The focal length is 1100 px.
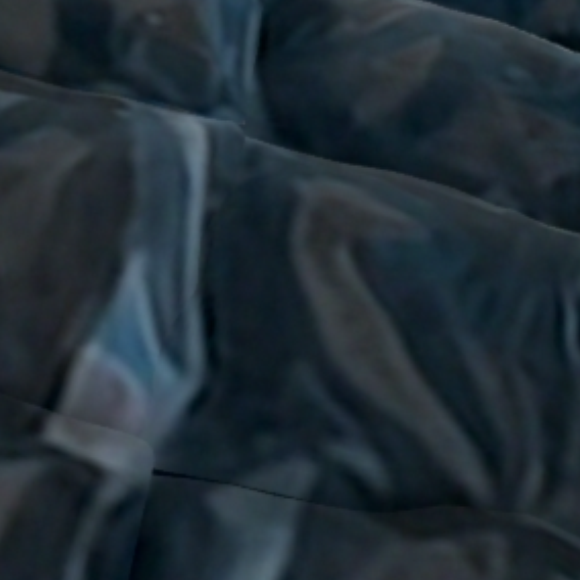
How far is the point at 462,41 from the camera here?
199 millimetres

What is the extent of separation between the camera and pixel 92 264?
0.144 meters

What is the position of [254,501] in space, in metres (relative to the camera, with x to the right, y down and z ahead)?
(-0.004, 0.024, 0.129)

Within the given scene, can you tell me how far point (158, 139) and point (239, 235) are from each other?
2.0 cm

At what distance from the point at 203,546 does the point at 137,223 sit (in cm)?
4.7

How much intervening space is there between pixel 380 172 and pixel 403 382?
0.149 ft

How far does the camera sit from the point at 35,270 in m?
0.141

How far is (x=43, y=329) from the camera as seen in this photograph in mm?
135

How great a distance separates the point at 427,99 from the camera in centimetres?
18.4

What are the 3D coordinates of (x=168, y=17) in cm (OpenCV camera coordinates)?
(-2.0, -4.5, 18.0)

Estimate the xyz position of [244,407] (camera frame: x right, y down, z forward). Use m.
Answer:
(-0.006, 0.014, 0.135)

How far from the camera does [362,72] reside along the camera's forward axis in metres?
0.185

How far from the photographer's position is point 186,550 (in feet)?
0.401

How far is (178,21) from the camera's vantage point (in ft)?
0.592

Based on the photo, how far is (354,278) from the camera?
0.497 ft

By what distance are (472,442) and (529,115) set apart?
0.074 m
